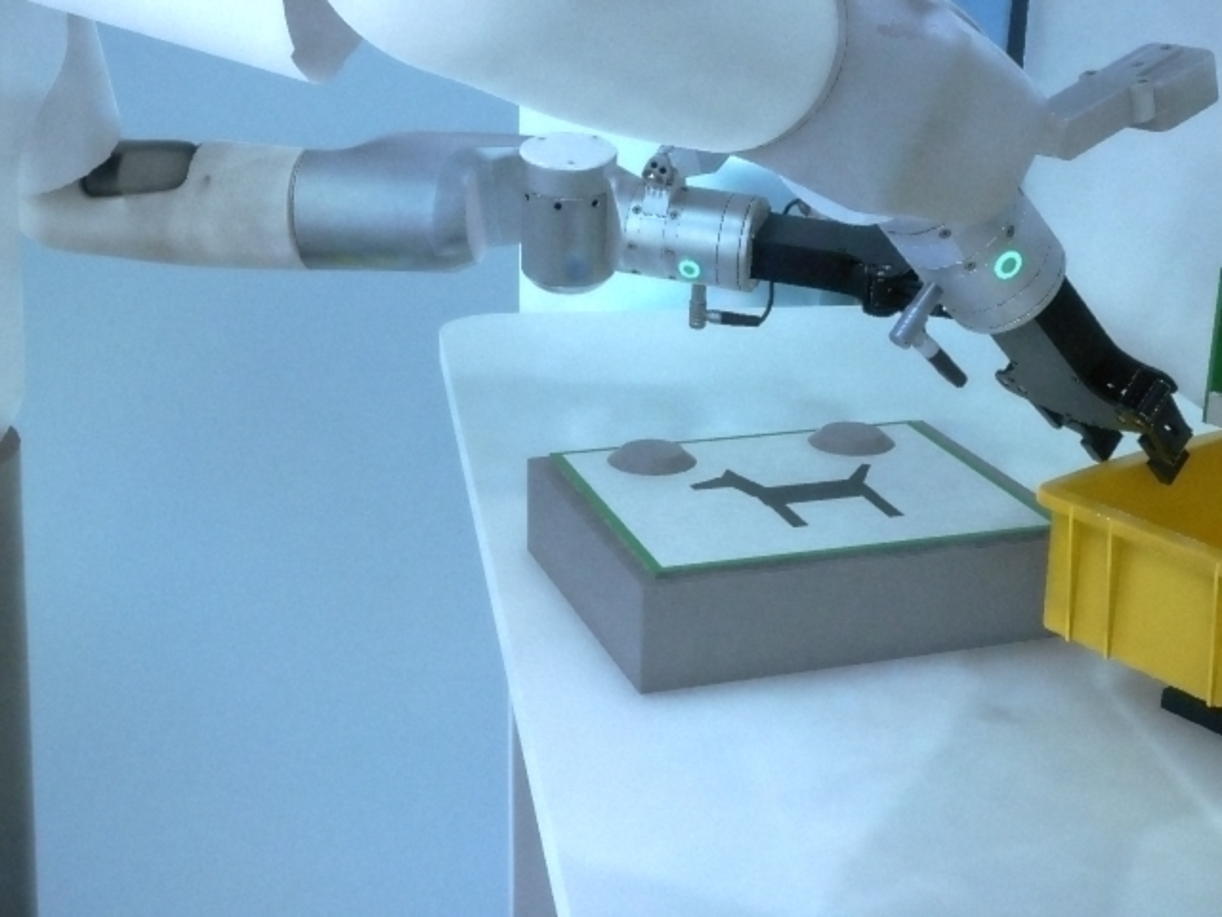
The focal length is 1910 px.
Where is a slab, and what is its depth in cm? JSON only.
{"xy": [667, 650], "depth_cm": 90.8}
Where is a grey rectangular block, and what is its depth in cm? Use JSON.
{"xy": [724, 528], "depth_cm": 95.6}
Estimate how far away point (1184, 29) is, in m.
1.381
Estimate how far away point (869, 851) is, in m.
0.782
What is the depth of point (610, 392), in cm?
137.1
